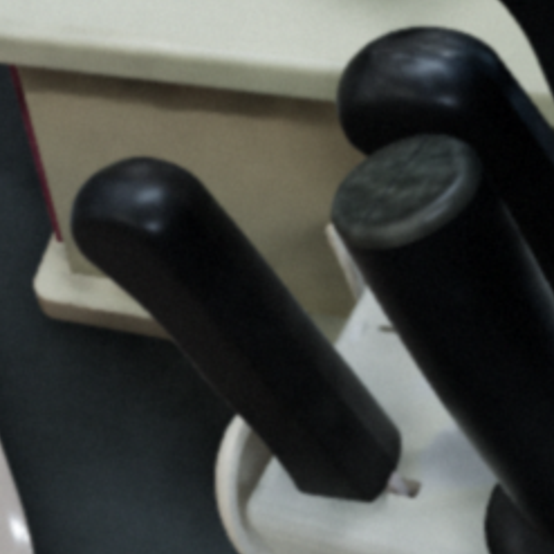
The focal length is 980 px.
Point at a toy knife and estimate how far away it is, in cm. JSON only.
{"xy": [234, 294], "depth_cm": 11.7}
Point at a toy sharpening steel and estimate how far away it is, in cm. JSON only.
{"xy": [481, 277], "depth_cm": 8.7}
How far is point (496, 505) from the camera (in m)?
0.118
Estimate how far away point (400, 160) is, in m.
0.092
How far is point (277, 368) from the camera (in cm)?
12.0
